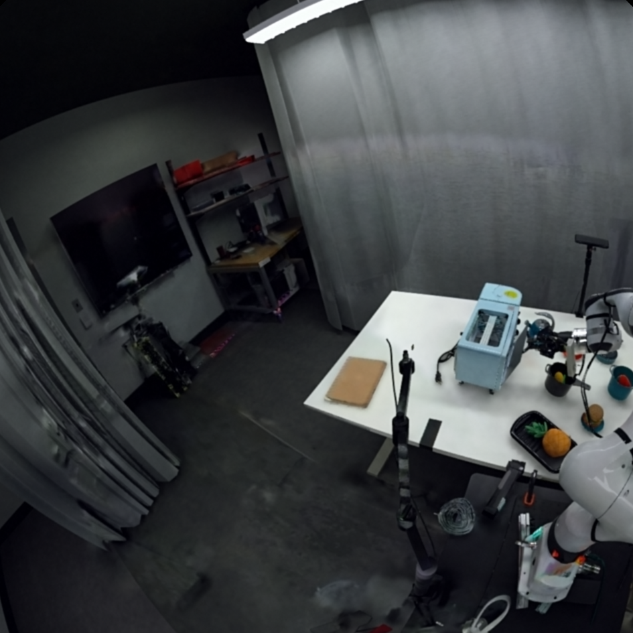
Operator: Distance of the point at x=511, y=522 from the lens, in inches?
Robot: Roughly 23.4 in.
Operator: From this vantage point, how far off is the brown cutting board at x=354, y=389, in inches?
Robot: The camera is 48.1 in from the brown cutting board at x=354, y=389.
Operator: Say whether the light blue toaster oven at x=500, y=304 is located less than 76 in from the camera that shot this.
Robot: yes
